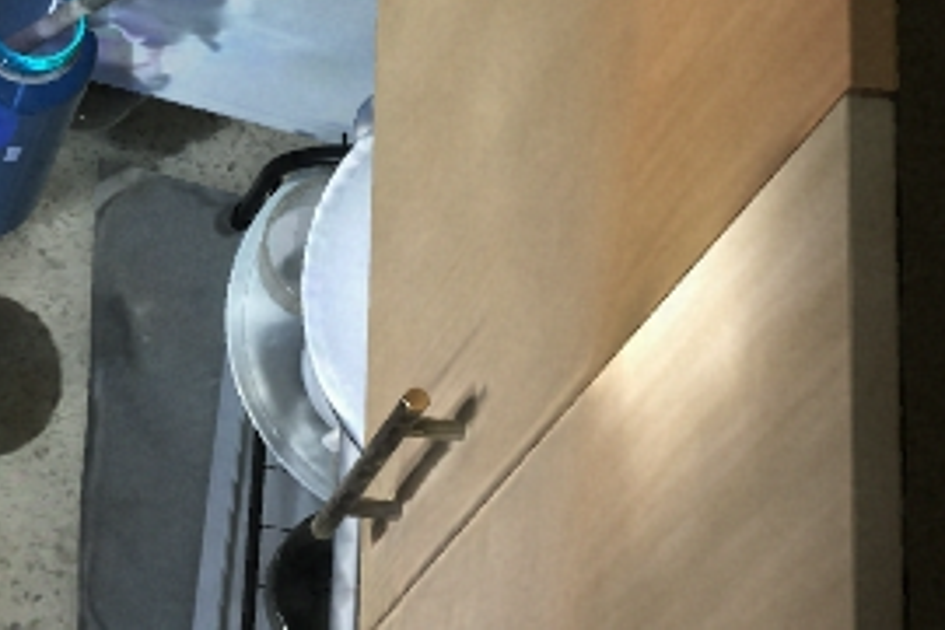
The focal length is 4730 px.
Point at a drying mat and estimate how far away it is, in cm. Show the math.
Location: (138, 302)
Edge pixels: (88, 393), (216, 406)
Size in pixels = √((216 - 88)² + (406 - 393)²) = 129 px
Actual size ≈ 8.2 cm
Distance = focal length × actual size / size in pixels = 4730 × 8.2 / 129 = 300.7 cm
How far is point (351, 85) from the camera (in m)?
2.859
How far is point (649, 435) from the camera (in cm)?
183.2
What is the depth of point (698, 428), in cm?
176.4
